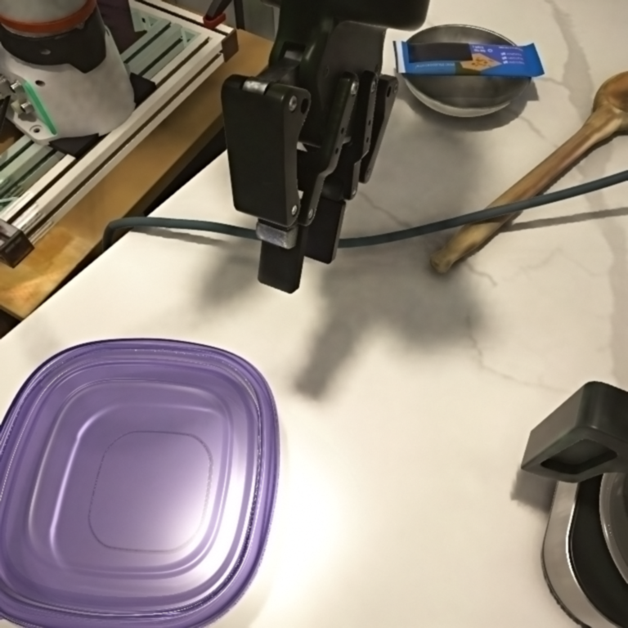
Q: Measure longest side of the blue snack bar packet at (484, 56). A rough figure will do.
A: 15 cm
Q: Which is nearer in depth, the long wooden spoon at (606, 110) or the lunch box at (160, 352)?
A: the lunch box
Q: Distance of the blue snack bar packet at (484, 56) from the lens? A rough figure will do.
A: 53 cm
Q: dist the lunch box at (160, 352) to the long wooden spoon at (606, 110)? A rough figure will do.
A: 47 cm
